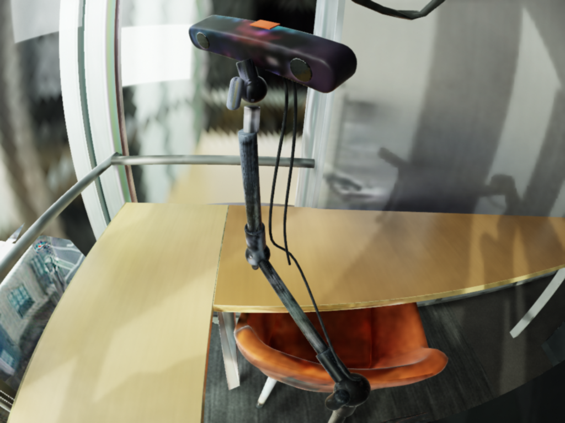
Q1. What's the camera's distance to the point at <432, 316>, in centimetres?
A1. ~147.8 cm

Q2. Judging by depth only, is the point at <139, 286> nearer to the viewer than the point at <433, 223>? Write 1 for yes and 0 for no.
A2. 1

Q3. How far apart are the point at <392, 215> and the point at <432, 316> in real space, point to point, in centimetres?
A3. ~95.5 cm

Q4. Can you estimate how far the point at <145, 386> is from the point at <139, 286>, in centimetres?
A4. ~29.7 cm

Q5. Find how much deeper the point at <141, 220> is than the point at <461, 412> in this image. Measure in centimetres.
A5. ~53.5 cm

